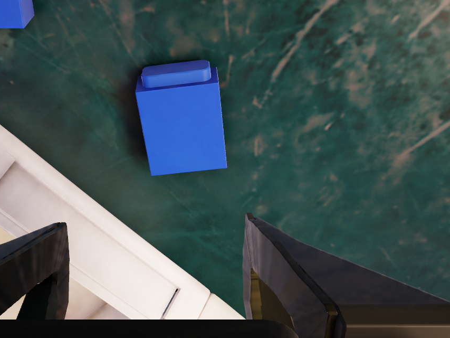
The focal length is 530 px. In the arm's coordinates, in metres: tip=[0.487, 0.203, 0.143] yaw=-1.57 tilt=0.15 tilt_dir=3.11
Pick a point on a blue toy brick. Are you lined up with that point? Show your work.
Blue toy brick: at (179, 127)
Where the gripper would land: (163, 129)
Error right in the image ≈ 0.006 m
Error up in the image ≈ 0.001 m
Image right, in the arm's axes = (cos(yaw), sin(yaw)) = (cos(-1.57), sin(-1.57)) = (0.001, -1.000)
Image up, in the arm's axes = (-sin(yaw), cos(yaw)) = (1.000, 0.001)
Move = error right × image right + error up × image up = 0.006 × (0.001, -1.000) + 0.001 × (1.000, 0.001) = (0.001, -0.006) m
New position = tip + move = (0.487, 0.203) + (0.001, -0.006) = (0.488, 0.197) m
Distance to move = √(0.001² + (-0.006)²) = 0.006 m
Lined up (within 0.02 m)? 0.006 < 0.02, so yes
